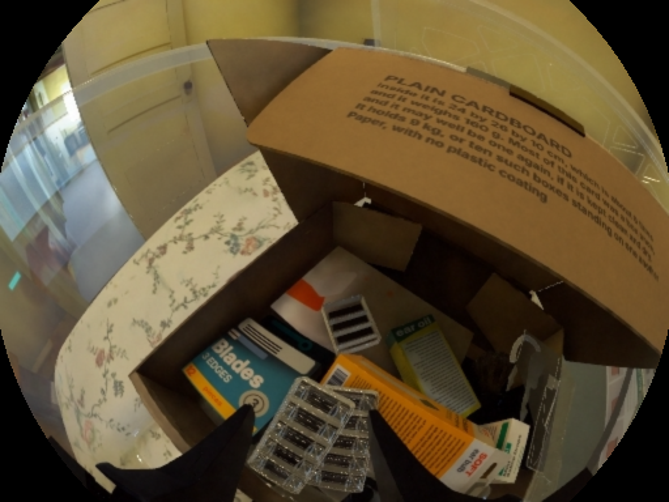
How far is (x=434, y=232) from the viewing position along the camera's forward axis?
11.45 inches

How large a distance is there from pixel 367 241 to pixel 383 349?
121 mm

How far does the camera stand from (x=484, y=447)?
0.276ft

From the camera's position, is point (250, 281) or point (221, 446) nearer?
point (221, 446)

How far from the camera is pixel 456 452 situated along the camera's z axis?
3.56 inches

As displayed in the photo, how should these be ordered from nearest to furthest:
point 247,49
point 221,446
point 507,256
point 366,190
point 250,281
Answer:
point 221,446
point 247,49
point 250,281
point 507,256
point 366,190

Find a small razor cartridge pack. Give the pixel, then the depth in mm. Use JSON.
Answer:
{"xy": [357, 320], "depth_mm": 214}

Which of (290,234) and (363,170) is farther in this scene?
(290,234)

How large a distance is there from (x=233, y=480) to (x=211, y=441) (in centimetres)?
2.4

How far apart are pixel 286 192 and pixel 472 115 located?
0.475 ft

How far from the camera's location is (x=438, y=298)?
10.77 inches

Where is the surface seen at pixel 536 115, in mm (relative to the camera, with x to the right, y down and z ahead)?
(101, -68, 74)

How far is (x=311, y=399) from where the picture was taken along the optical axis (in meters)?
0.122

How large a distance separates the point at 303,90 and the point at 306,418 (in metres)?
0.183

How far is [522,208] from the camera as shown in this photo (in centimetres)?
6.2

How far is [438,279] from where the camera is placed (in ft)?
0.919

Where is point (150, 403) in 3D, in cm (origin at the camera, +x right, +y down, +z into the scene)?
(-11.7, 9.7, 9.6)

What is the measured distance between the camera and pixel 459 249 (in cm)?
28.3
